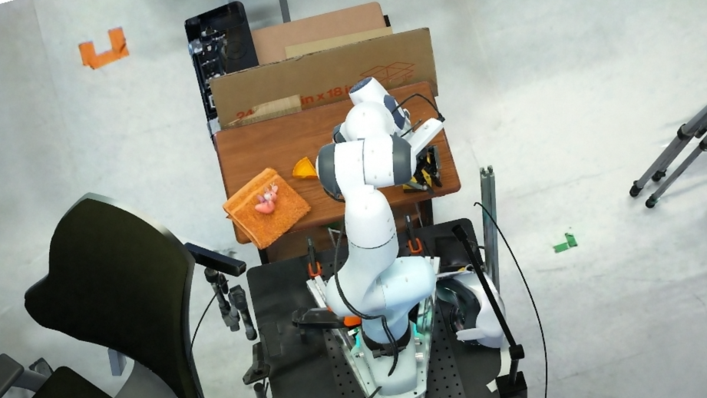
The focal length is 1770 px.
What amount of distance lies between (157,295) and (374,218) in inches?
26.86

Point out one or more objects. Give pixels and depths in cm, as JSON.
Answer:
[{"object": "office chair", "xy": [131, 310], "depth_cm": 442.9}, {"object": "pink plush toy", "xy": [266, 208], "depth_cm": 459.5}]

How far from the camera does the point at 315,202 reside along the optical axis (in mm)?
4651

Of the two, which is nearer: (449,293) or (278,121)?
(449,293)

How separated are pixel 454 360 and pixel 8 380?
114.6 centimetres

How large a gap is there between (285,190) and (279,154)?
13.1cm

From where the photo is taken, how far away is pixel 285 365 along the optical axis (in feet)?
14.614

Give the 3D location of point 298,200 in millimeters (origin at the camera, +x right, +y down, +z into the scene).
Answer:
(-142, 3, 4625)

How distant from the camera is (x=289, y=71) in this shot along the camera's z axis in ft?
15.483

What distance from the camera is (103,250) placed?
4.333m

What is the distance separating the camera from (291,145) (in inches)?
186.73

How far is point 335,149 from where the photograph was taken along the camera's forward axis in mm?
3897

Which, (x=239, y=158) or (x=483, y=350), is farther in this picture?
(x=239, y=158)

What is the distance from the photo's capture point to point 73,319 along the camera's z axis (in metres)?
4.633

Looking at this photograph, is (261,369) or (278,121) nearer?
(261,369)

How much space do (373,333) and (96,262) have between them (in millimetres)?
718

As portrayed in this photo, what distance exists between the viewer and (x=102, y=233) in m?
4.320

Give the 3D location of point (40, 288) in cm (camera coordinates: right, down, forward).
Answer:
(-80.1, 22.9, 454.5)
